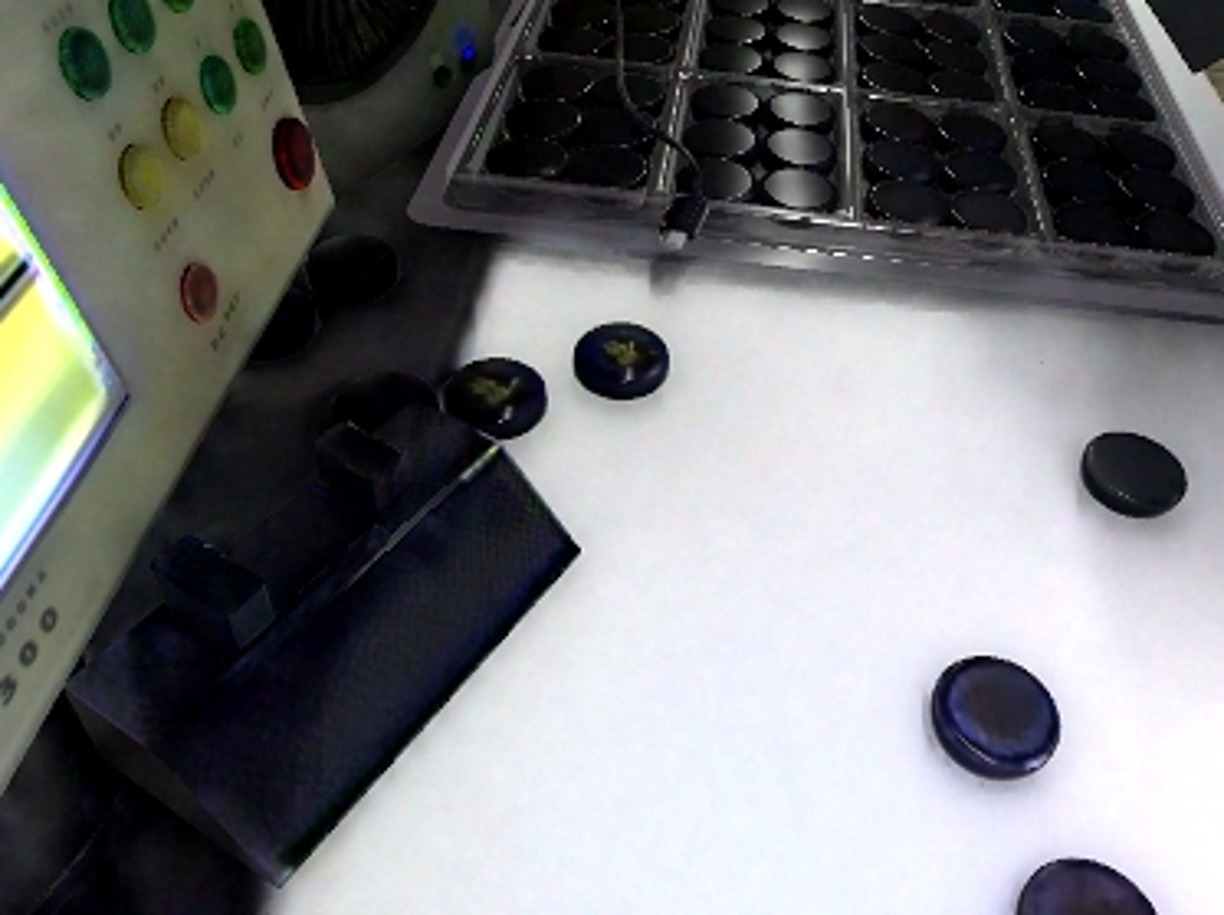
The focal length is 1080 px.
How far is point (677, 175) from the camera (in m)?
0.403
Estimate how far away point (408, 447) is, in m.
0.283
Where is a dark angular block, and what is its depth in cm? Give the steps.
Position in the image: (257, 736)
Edge pixels: (152, 796), (481, 429)
Size in pixels = sqrt((481 - 152)^2 + (796 - 429)^2) = 493 px
Actual size: about 11.1 cm
Distance from the camera = focal length * actual size / size in pixels = 1080 * 11.1 / 493 = 24.3 cm
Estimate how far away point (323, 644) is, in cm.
24.4
